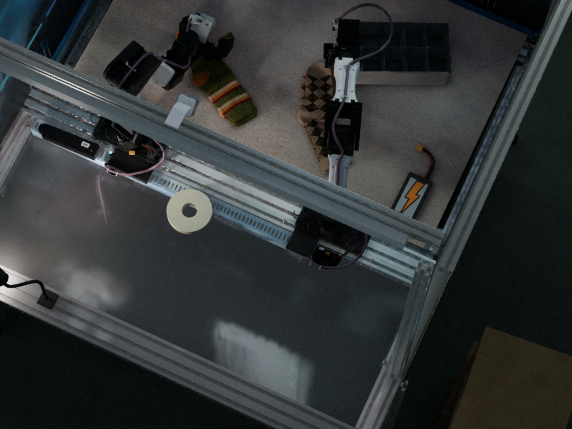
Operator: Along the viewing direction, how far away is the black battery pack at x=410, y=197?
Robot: 14.4 feet or so.
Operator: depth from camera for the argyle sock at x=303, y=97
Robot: 14.8 feet from the camera.
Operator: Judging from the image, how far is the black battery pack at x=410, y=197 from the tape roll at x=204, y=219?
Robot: Straight line: 1.8 feet.
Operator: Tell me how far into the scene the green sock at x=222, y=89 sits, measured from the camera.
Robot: Estimated at 14.8 feet.
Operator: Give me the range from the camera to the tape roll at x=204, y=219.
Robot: The depth is 14.4 feet.
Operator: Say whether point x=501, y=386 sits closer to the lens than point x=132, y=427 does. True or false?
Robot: true
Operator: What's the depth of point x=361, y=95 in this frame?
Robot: It's about 14.8 feet away.
